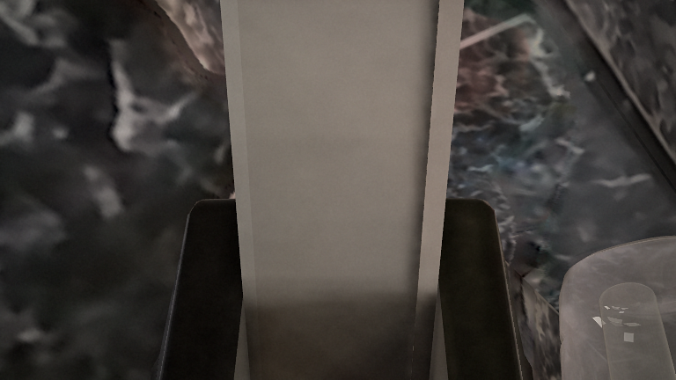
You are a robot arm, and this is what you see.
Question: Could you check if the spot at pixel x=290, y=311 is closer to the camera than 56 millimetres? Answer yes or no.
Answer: no

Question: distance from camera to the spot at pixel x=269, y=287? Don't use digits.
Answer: seventy-three millimetres

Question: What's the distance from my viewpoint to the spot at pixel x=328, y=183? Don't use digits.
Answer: sixty-eight millimetres

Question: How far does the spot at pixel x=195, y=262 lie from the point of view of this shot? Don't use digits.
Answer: seventy-seven millimetres

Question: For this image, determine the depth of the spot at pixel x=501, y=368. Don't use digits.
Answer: sixty-eight millimetres

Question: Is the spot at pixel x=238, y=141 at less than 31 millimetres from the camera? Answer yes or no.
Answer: no

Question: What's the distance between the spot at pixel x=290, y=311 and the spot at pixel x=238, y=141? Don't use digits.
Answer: nineteen millimetres

